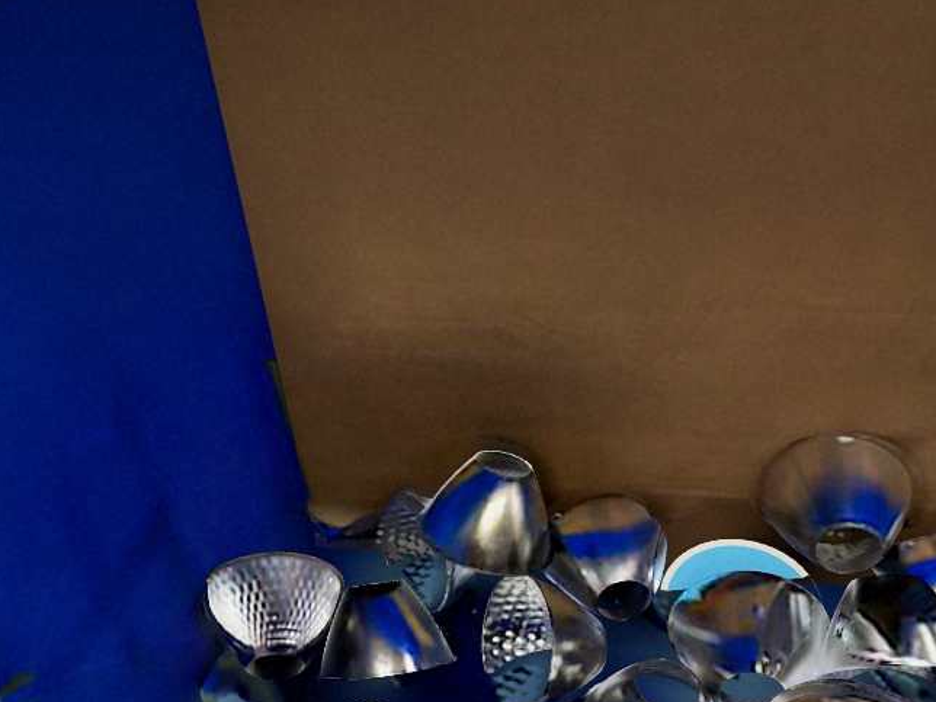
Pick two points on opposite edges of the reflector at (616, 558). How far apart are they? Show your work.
Physical size ≈ 6.7 cm
Endpoints: (551, 517), (658, 585)
Size in the image = √((658 - 551)² + (585 - 517)²) = 127 px
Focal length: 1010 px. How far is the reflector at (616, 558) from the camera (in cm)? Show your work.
Distance = focal length × physical size / size in the image = 1010 × 6.7 / 127 = 53.3 cm
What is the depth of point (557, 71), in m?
0.440
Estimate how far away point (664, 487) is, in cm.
54.7
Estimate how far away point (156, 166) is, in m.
0.464
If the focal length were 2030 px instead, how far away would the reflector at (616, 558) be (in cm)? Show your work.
Distance = focal length × physical size / size in the image = 2030 × 6.7 / 127 = 107.1 cm
